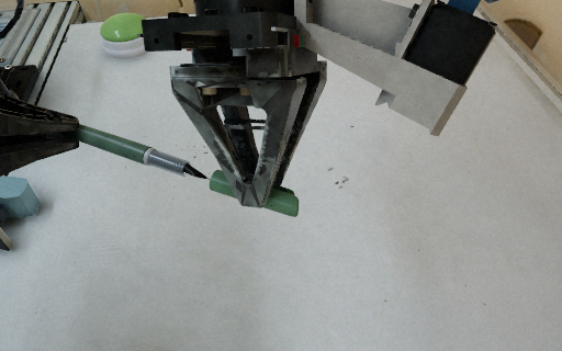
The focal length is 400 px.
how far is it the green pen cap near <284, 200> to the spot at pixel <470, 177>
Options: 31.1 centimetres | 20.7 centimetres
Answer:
31.1 centimetres
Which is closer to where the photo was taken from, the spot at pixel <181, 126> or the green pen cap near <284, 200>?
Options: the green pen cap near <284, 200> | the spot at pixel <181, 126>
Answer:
the green pen cap near <284, 200>
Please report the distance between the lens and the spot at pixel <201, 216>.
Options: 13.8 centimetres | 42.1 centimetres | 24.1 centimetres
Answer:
42.1 centimetres
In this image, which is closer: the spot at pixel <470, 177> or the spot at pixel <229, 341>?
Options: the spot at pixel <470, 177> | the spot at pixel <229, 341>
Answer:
the spot at pixel <229, 341>
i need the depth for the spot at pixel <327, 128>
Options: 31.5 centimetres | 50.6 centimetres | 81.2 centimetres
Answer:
50.6 centimetres
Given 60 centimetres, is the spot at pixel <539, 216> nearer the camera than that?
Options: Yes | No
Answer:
Yes
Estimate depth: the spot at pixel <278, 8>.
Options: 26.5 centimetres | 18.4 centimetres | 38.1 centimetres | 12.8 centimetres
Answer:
18.4 centimetres
